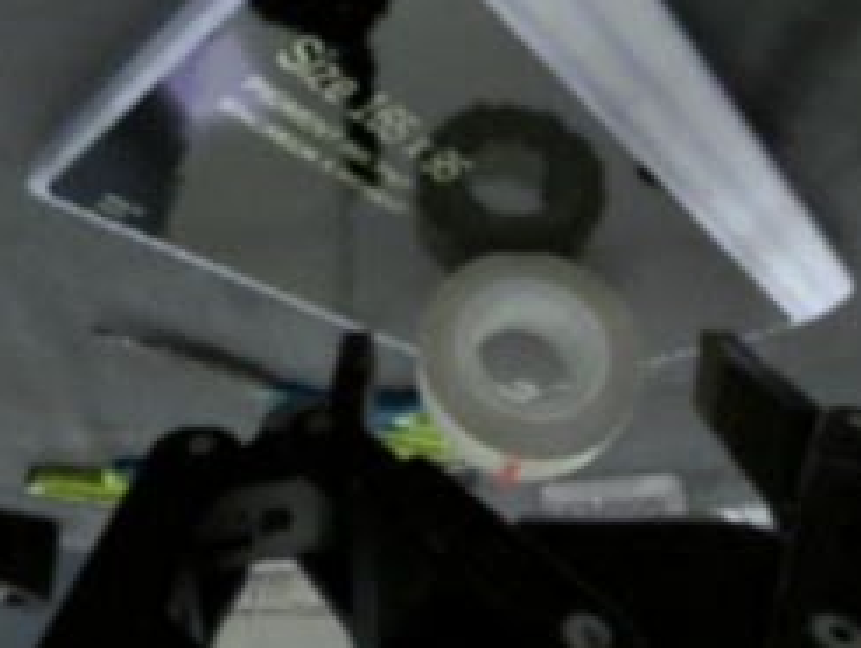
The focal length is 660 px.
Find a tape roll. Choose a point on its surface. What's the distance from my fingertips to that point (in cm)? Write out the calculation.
Where the fingertips would meet: at (531, 350), depth ≈ 16.8 cm
Tape roll: at (456, 376), depth ≈ 14.9 cm
Ahead = object depth - fingertip depth = 14.9 - 16.8 = -1.9 cm
Right of the fingertips ≈ -2.0 cm
Down from the fingertips ≈ 0.3 cm
Distance = sqrt(ahead^2 + right^2 + down^2) = sqrt((-1.9)^2 + (-2.0)^2 + 0.3^2) = 2.8 cm
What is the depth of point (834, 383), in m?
0.30
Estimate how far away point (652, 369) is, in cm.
28.5
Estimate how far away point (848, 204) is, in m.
0.18
